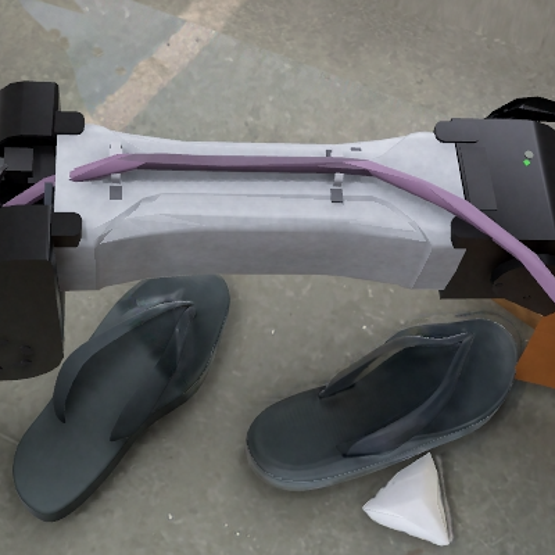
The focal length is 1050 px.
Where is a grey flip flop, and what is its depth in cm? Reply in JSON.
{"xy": [469, 369], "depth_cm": 87.5}
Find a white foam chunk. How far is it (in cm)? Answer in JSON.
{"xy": [391, 508], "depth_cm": 80.5}
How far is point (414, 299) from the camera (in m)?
0.932
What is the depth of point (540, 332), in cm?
84.8
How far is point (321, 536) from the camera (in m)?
0.821
